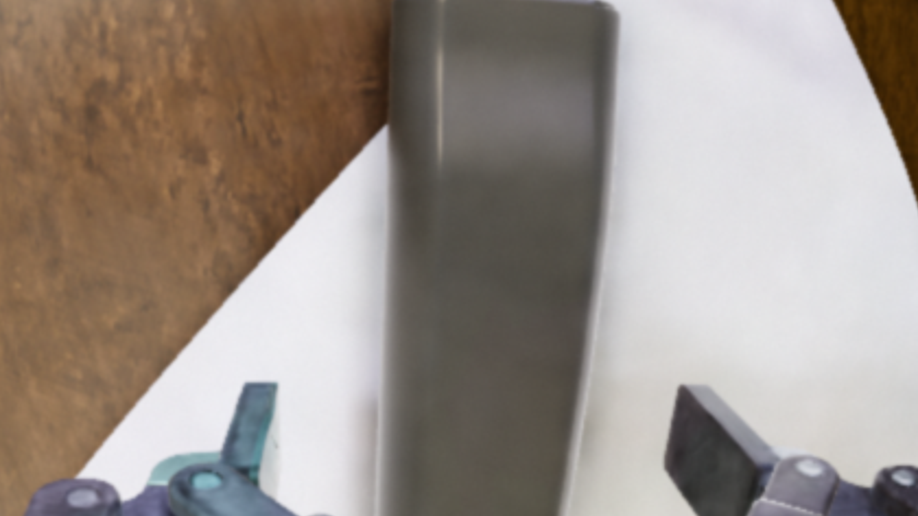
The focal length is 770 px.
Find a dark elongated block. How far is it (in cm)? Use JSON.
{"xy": [468, 458], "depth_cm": 18.6}
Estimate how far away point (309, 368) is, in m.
0.204
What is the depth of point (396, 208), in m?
0.177
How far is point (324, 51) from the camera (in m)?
0.180
